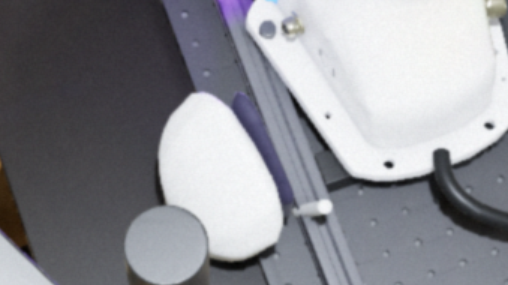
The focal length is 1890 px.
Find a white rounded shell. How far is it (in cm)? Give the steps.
Position in the image: (225, 155)
Edges: (175, 109), (277, 240)
Apparent size = sqrt((277 - 175)**2 + (240 - 109)**2) = 166 px
Physical size ~ 11.4 cm
Depth = focal length * physical size / apparent size = 1890 * 11.4 / 166 = 129.8 cm
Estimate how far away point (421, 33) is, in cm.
130.4
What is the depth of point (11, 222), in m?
2.212
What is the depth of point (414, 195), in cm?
140.1
